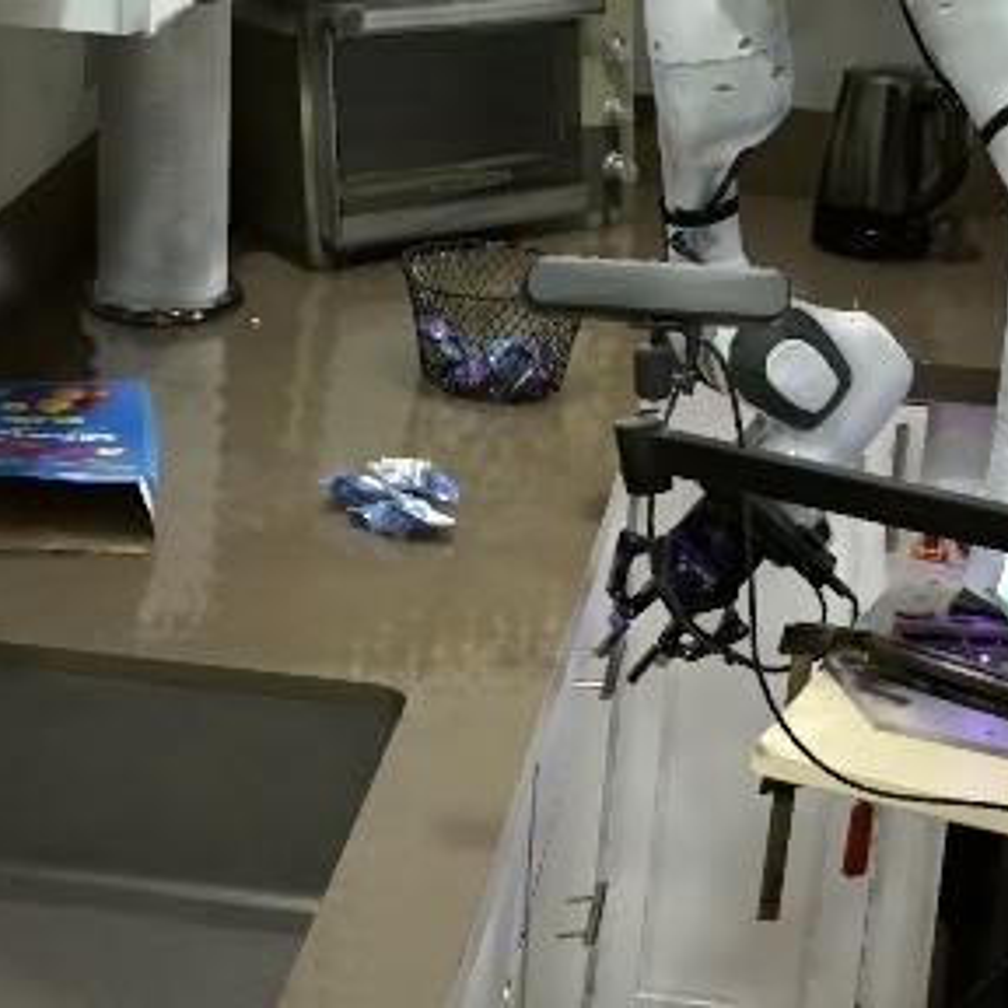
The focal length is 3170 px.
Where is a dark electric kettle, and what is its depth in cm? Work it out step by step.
Pixel: (873, 141)
Endpoints: (883, 230), (914, 63)
Span in pixels = √((914 − 883)² + (230 − 63)²) = 170 px
Actual span ≈ 18.3 cm
Distance = focal length × actual span ÷ span in pixels = 3170 × 18.3 ÷ 170 = 341.2 cm
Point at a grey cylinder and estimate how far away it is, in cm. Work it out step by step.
Pixel: (155, 96)
Endpoints: (98, 152), (226, 152)
Span in pixels = 226 − 98 = 128 px
Actual span ≈ 12.3 cm
Distance = focal length × actual span ÷ span in pixels = 3170 × 12.3 ÷ 128 = 304.6 cm
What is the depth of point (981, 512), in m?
1.979
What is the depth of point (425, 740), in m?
2.183
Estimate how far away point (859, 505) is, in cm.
201.3
